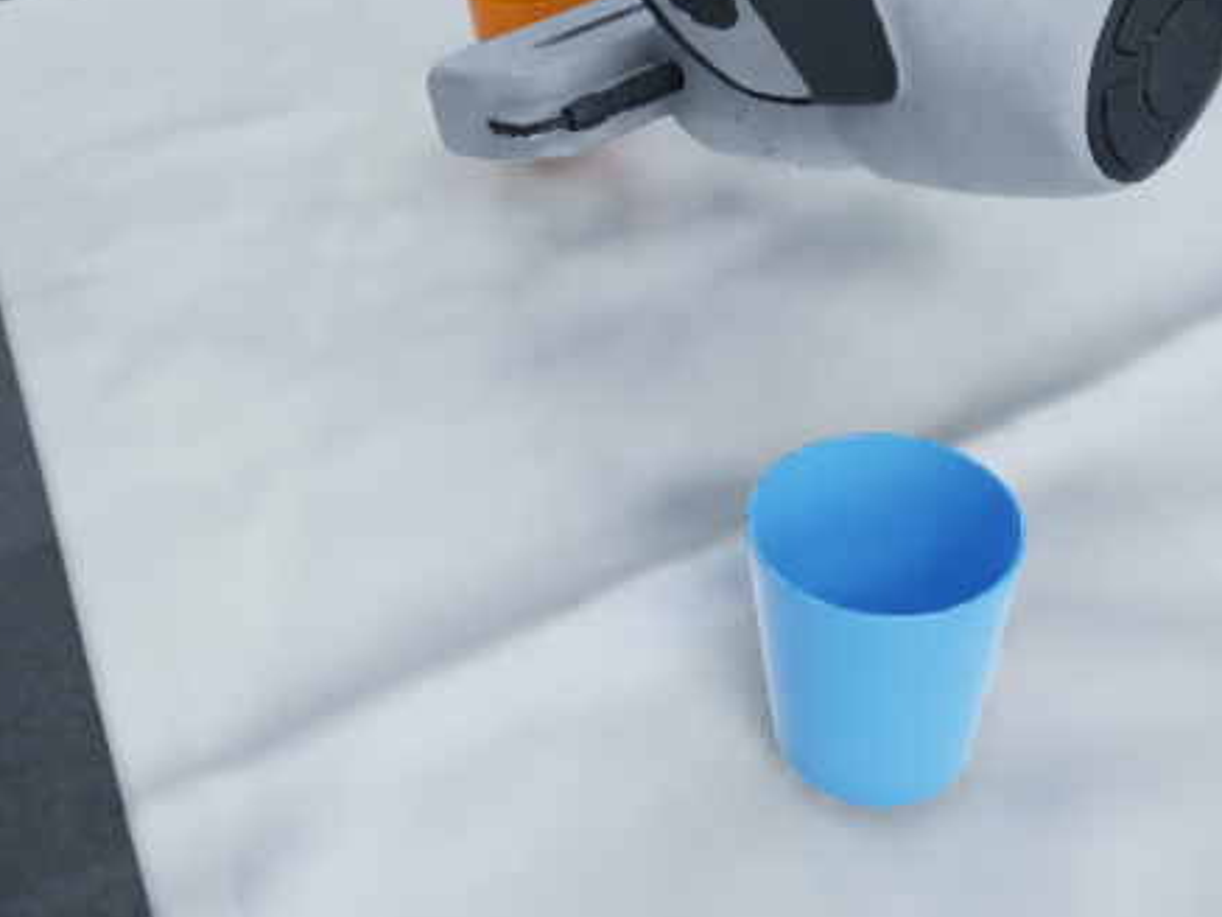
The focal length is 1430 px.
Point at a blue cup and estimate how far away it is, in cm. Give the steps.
Pixel: (904, 529)
Edge pixels: (813, 787), (911, 436)
Span in the image = √((911 - 813)² + (787 - 436)²) = 364 px
Physical span ≈ 9.3 cm
Distance = focal length · physical span / span in the image = 1430 · 9.3 / 364 = 36.5 cm
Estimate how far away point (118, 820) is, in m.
1.303
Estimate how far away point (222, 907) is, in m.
0.373
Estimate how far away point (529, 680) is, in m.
0.419
